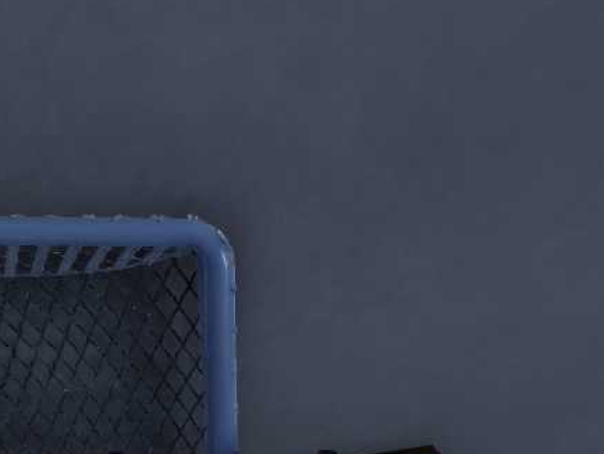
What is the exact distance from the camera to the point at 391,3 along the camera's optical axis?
13.4cm

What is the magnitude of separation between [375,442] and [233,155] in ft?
0.533

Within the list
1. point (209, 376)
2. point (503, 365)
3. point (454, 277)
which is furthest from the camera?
point (503, 365)

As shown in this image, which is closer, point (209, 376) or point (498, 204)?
point (209, 376)

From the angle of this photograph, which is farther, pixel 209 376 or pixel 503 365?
pixel 503 365

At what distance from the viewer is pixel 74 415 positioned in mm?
188

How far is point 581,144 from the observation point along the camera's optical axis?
0.547 ft

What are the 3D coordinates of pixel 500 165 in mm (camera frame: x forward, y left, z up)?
(165, -65, 21)

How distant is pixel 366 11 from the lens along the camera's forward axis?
134 mm

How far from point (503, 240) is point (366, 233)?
0.170ft

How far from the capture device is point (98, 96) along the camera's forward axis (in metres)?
0.129

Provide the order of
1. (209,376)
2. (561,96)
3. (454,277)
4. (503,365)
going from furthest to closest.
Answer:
1. (503,365)
2. (454,277)
3. (561,96)
4. (209,376)

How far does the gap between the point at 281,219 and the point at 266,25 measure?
65 mm

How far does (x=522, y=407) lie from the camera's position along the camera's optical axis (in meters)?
0.225

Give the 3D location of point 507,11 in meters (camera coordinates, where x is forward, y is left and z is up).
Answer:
(0.142, -0.058, 0.064)

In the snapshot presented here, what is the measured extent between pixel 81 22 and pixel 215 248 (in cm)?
8.0

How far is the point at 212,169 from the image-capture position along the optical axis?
14.7cm

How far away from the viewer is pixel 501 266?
18.5cm

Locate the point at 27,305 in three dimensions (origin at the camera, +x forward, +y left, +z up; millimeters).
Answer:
(154, 111, -32)

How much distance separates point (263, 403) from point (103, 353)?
77 millimetres

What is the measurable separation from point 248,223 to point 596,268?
137 mm

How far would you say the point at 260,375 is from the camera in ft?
0.633
